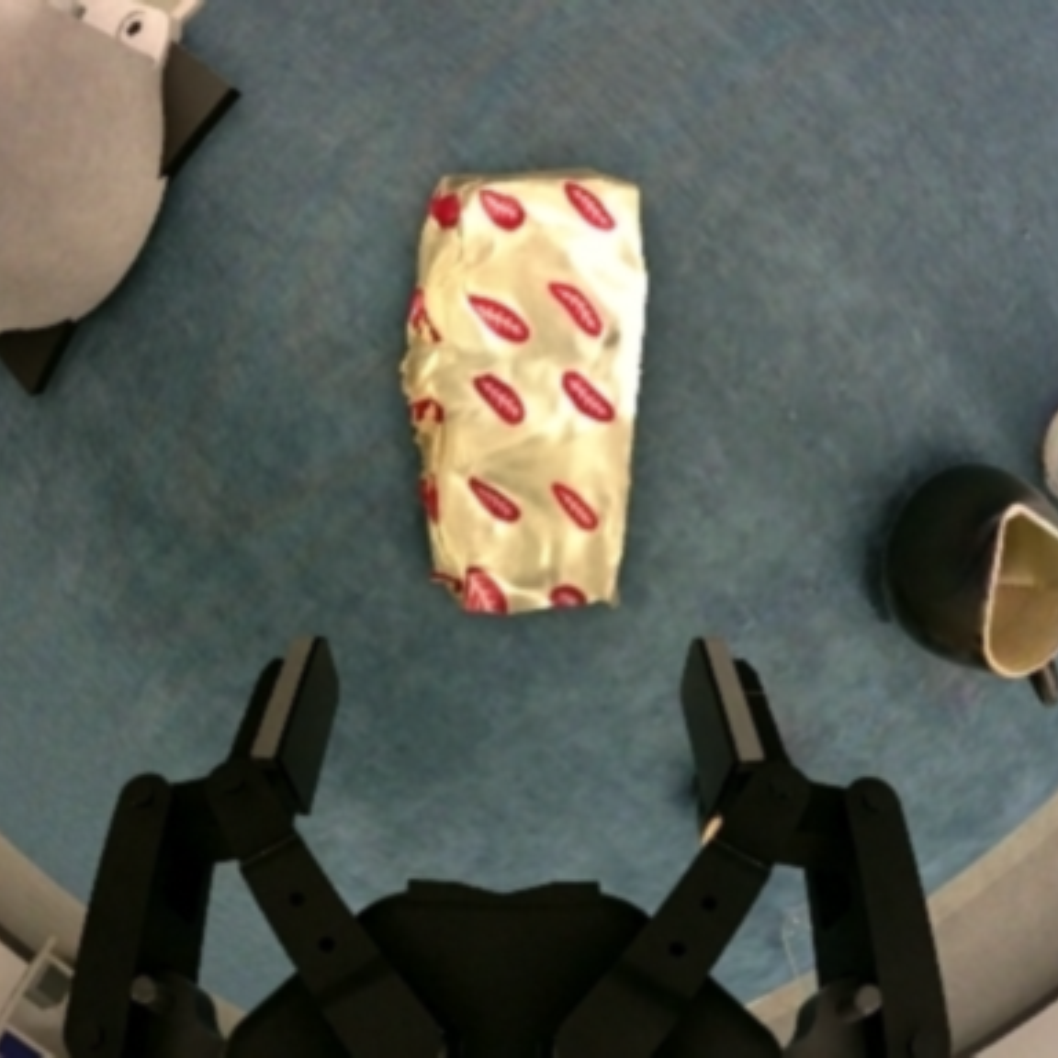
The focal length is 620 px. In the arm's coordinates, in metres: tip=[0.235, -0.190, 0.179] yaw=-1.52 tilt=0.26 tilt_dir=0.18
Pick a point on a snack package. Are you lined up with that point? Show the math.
Snack package: pixel (552, 483)
Spot straight below the gripper: (520, 535)
Gap right in the image: about 0.011 m
Gap up in the image: about 0.020 m
Image right, in the arm's axes = (cos(yaw), sin(yaw)) = (cos(-1.52), sin(-1.52)) = (0.051, -0.999)
Image up, in the arm's axes = (-sin(yaw), cos(yaw)) = (0.999, 0.051)
Move = gap right * image right + gap up * image up = 0.011 * (0.051, -0.999) + 0.020 * (0.999, 0.051) = (0.021, -0.010) m
Target = tip + move = (0.235, -0.190) + (0.021, -0.010) = (0.256, -0.200) m
Distance to move = sqrt(0.021^2 + (-0.010)^2) = 0.023 m
Lined up (within 0.02 m)? 0.023 >= 0.02, so no
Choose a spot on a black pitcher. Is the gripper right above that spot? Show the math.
Black pitcher: pixel (951, 541)
Spot straight below the gripper: (520, 535)
Gap right in the image: about 0.166 m
Gap up in the image: about 0.008 m
Image right, in the arm's axes = (cos(yaw), sin(yaw)) = (cos(-1.52), sin(-1.52)) = (0.051, -0.999)
Image up, in the arm's axes = (-sin(yaw), cos(yaw)) = (0.999, 0.051)
Move = gap right * image right + gap up * image up = 0.166 * (0.051, -0.999) + 0.008 * (0.999, 0.051) = (0.016, -0.165) m
Target = tip + move = (0.235, -0.190) + (0.016, -0.165) = (0.251, -0.355) m
Distance to move = sqrt(0.016^2 + (-0.165)^2) = 0.166 m
Lined up (within 0.02 m)? 0.166 >= 0.02, so no
